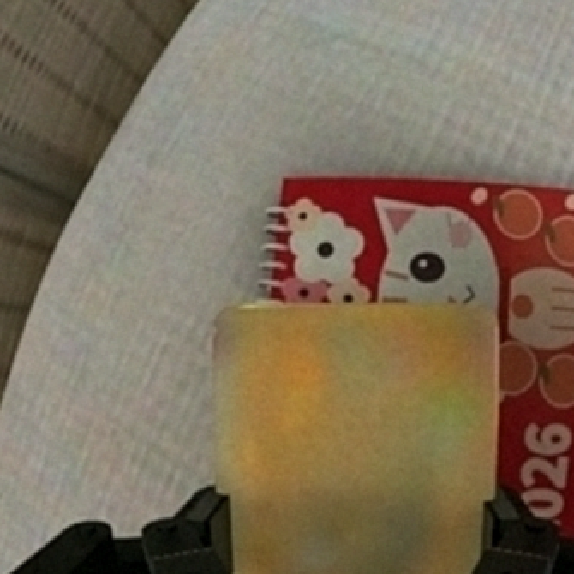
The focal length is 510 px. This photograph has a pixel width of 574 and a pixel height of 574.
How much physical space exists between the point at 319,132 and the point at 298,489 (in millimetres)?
175

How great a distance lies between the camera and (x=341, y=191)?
0.215 meters

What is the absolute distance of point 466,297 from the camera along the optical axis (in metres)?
0.194

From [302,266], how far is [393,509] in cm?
11.9

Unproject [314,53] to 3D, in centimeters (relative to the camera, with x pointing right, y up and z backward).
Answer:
(1.1, 12.3, -25.3)

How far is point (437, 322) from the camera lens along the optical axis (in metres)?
0.121

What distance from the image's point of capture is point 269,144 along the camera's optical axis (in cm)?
24.9

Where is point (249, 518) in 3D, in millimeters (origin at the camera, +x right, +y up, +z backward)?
(-11, -59, -123)

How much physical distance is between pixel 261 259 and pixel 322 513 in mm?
140

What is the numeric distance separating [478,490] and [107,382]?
0.649ft

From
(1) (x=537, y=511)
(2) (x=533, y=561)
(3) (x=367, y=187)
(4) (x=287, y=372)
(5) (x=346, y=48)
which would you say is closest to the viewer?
(2) (x=533, y=561)

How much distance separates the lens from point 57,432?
0.257 m

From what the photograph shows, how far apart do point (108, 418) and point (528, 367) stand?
20.2 centimetres

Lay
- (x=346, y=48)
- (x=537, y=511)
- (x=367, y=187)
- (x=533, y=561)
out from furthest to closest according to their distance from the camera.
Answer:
(x=346, y=48) → (x=367, y=187) → (x=537, y=511) → (x=533, y=561)

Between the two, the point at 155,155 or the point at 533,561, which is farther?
the point at 155,155

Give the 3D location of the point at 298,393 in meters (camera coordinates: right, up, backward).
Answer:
(0.003, -0.026, -0.125)

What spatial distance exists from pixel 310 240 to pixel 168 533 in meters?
0.140

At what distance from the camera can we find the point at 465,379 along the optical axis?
11.7 cm

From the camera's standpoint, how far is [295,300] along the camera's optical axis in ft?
0.700

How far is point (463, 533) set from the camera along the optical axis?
0.112 m

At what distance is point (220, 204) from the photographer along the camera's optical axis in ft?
0.822

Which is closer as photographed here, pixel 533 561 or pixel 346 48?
pixel 533 561

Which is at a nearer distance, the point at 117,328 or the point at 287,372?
the point at 287,372
